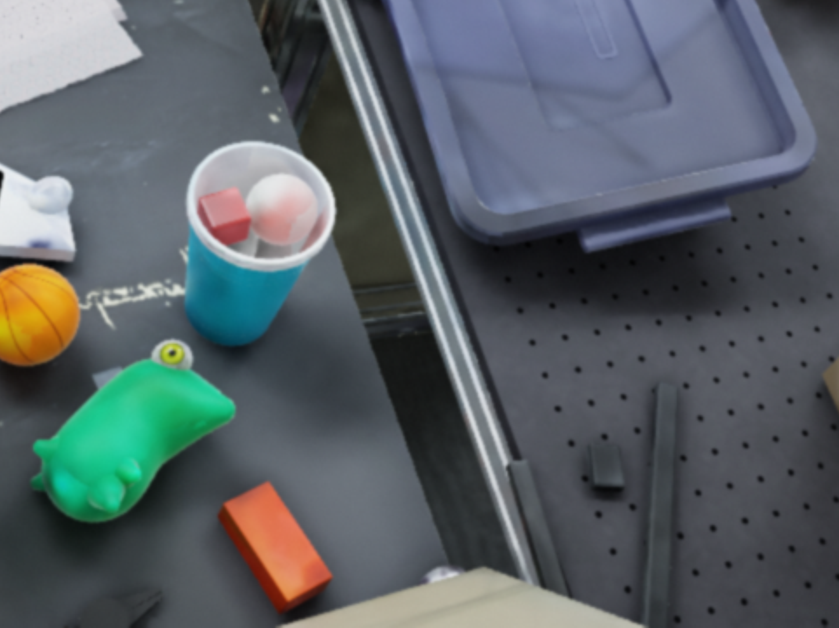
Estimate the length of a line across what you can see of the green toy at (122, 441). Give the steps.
Real span ≈ 11.3 cm
Edge pixels: (52, 501), (200, 376)
Span in the image = √((200 − 52)² + (501 − 376)²) = 194 px
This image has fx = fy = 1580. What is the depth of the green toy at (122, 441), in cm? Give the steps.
Depth = focal length × real span / span in the image = 1580 × 11.3 / 194 = 92.0 cm
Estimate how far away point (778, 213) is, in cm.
120.9
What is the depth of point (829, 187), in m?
1.245
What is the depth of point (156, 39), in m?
1.208
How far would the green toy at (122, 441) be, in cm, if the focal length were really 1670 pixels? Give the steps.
Depth = focal length × real span / span in the image = 1670 × 11.3 / 194 = 97.3 cm
